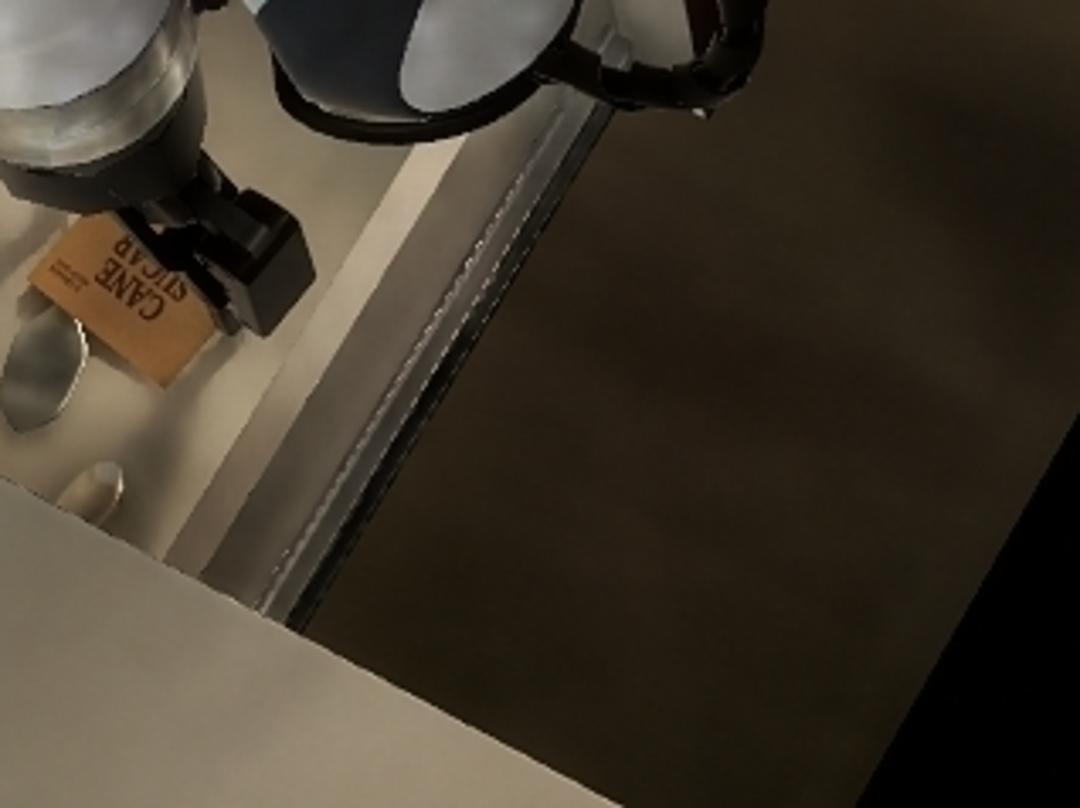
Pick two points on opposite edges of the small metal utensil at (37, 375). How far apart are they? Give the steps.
Real span ≈ 4.3 cm
Endpoints: (11, 427), (69, 312)
Span in the image = √((69 - 11)² + (427 - 312)²) = 129 px
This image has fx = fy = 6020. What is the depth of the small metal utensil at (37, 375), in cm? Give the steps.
Depth = focal length · real span / span in the image = 6020 · 4.3 / 129 = 200.7 cm
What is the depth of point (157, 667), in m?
1.769
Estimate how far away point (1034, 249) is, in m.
2.694
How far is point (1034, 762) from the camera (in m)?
2.592
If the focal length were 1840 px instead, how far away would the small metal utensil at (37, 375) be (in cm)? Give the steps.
Depth = focal length · real span / span in the image = 1840 · 4.3 / 129 = 61.3 cm
